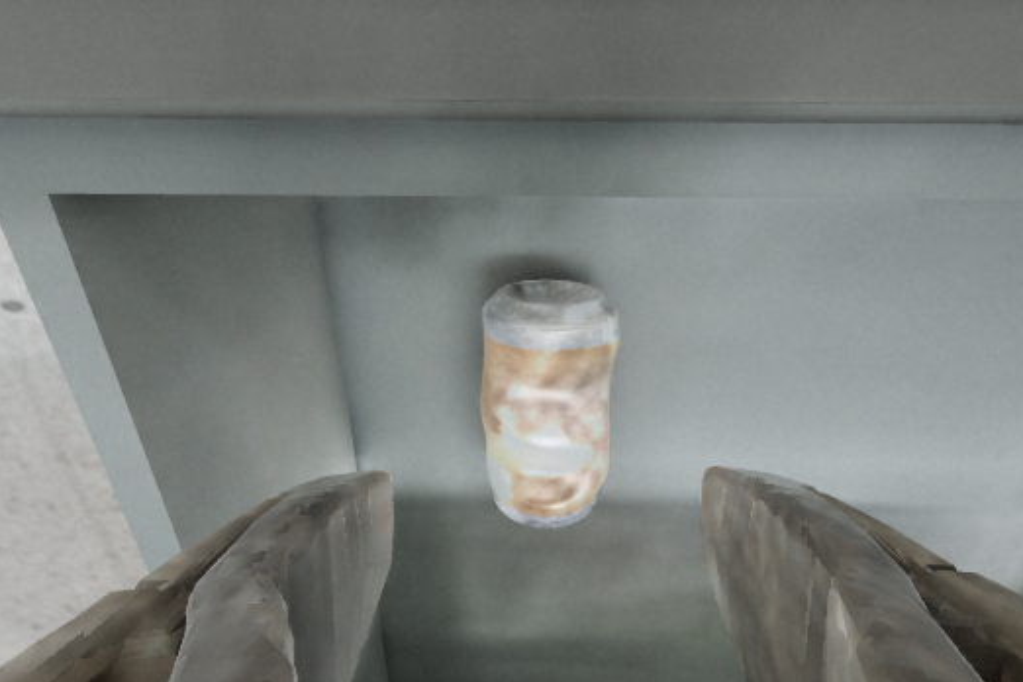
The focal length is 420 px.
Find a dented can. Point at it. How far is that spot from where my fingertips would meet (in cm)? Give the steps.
Where the fingertips would meet: pixel (545, 495), depth ≈ 9.4 cm
Dented can: pixel (541, 324), depth ≈ 16.2 cm
Forward = object depth - fingertip depth = 16.2 - 9.4 = 6.8 cm
Right of the fingertips ≈ 0.1 cm
Down from the fingertips ≈ -4.3 cm
Total distance = sqrt(forward^2 + right^2 + down^2) = sqrt(6.8^2 + 0.1^2 + (-4.3)^2) = 8.0 cm
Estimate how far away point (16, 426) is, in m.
0.43
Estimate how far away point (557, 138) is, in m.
0.08
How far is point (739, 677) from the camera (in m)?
0.34
